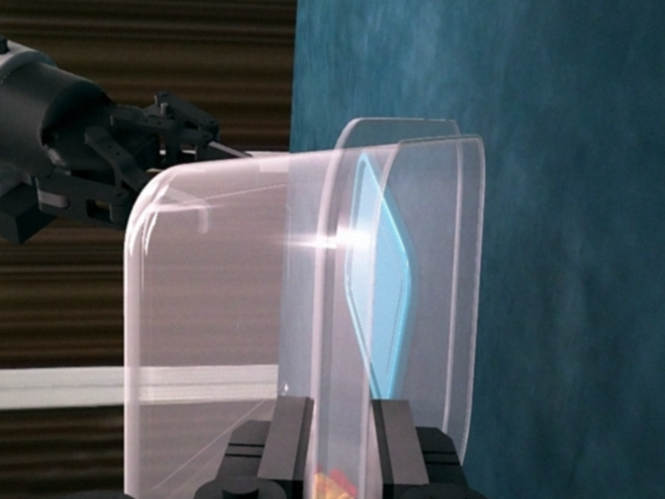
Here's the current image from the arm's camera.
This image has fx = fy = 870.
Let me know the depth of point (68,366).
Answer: approx. 45.9 in
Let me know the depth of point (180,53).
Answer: approx. 56.4 in
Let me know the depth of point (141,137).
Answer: approx. 22.6 in
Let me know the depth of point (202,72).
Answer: approx. 56.9 in
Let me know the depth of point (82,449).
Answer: approx. 44.2 in
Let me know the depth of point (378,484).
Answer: approx. 5.1 in
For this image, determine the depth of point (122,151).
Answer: approx. 21.6 in
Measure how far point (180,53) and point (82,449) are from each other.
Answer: approx. 26.2 in
